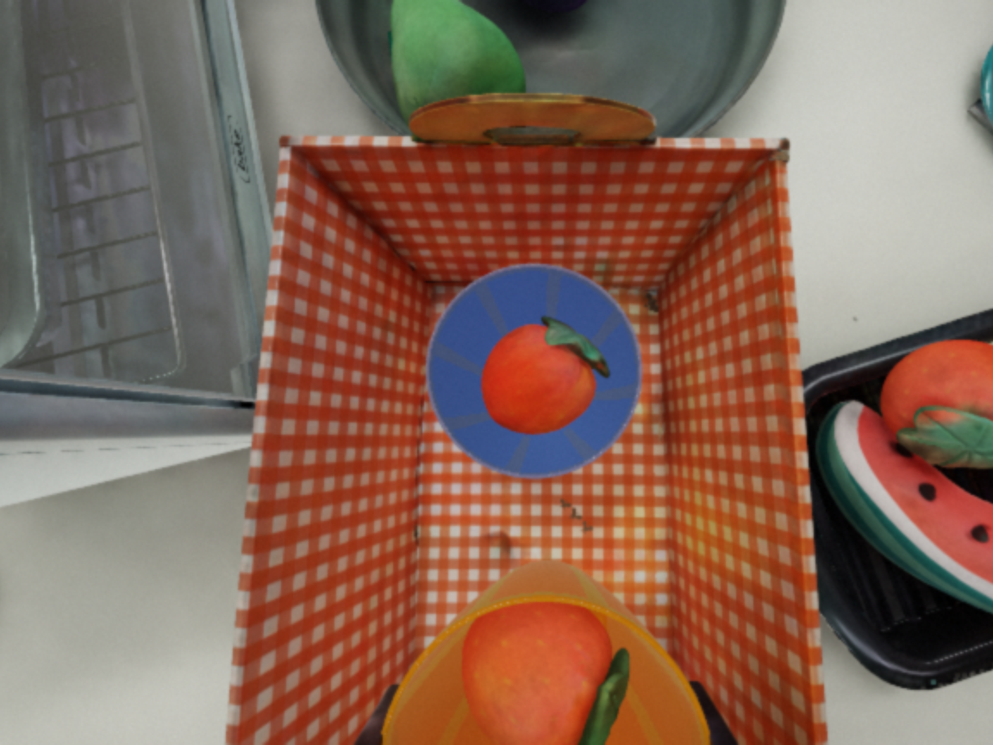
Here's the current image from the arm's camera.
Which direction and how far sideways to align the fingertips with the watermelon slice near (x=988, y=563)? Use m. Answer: Right by 0.19 metres.
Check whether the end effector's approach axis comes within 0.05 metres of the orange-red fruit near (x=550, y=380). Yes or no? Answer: No.
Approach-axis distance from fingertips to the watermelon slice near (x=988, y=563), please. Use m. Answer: 0.05 metres.
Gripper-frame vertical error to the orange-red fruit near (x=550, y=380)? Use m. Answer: Up by 0.10 metres.
